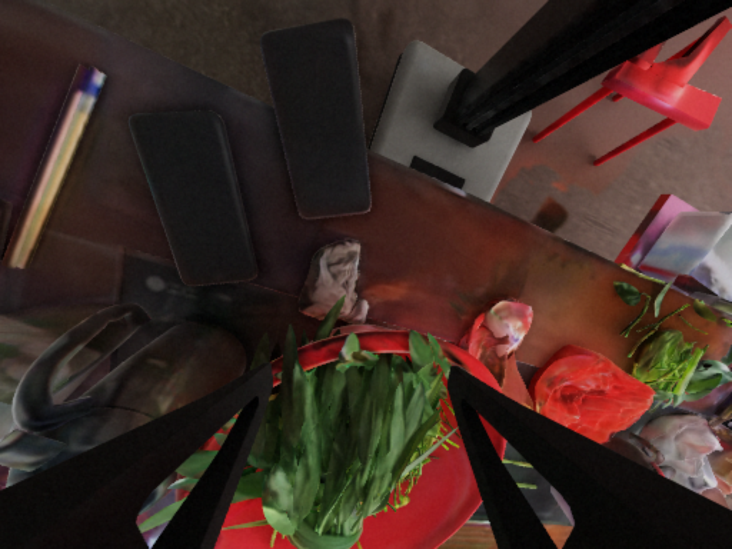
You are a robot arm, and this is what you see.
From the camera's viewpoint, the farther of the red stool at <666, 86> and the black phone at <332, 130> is the red stool.
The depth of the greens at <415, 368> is 6.9 inches.
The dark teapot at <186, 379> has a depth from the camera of 7.9 inches.
